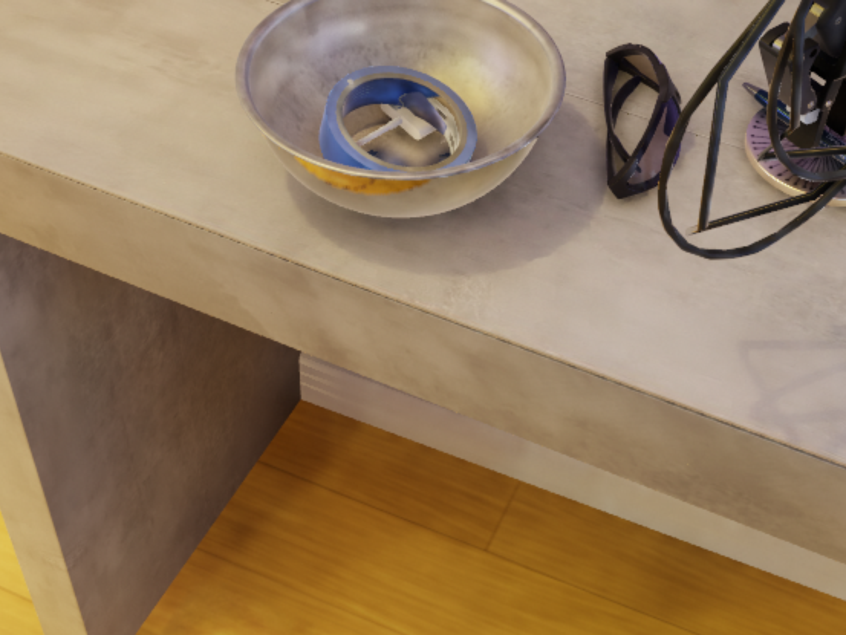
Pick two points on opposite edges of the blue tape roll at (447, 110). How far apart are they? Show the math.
True size: about 9.8 cm
Edges: (322, 118), (474, 118)
Size in pixels = 474 - 322 = 152 px
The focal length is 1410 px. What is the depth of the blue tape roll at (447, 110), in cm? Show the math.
Distance = focal length * true size / size in pixels = 1410 * 9.8 / 152 = 90.9 cm
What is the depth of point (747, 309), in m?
0.823
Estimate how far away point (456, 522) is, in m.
1.626
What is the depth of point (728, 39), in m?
1.000
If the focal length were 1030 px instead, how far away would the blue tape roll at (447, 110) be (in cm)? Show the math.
Distance = focal length * true size / size in pixels = 1030 * 9.8 / 152 = 66.4 cm
